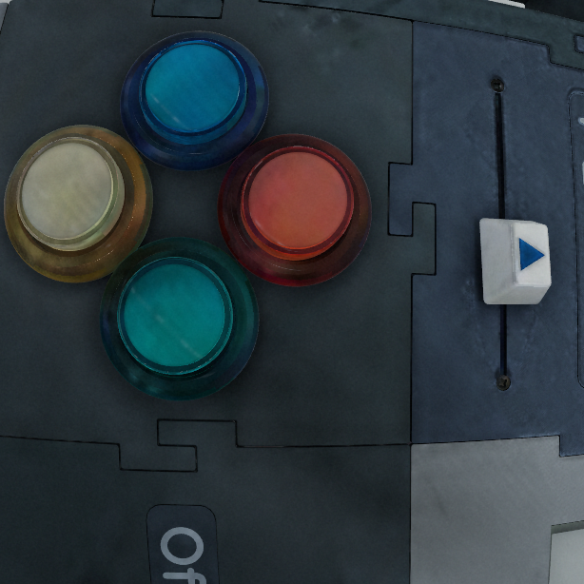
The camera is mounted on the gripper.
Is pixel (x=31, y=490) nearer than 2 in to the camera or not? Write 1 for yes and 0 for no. 0
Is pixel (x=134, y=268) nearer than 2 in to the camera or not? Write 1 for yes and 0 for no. 0
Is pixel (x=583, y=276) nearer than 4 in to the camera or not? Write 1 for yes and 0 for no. 0
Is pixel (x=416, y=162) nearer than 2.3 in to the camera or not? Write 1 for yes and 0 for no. 0
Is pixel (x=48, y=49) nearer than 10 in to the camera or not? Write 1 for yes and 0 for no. 1
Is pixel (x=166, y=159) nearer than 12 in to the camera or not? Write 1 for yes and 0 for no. 1
